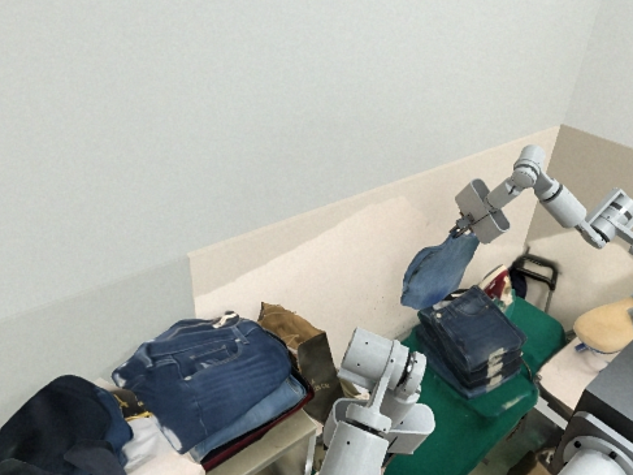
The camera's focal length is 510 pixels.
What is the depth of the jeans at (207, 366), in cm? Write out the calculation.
Actual size ≈ 27.5 cm
Edges: (148, 413), (261, 326)
Apparent size = √((261 − 148)² + (413 − 326)²) = 143 px
Distance = focal length × actual size / apparent size = 510 × 27.5 / 143 = 98.1 cm
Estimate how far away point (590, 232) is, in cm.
128.8
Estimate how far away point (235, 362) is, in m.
1.02
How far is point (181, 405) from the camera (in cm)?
93.7
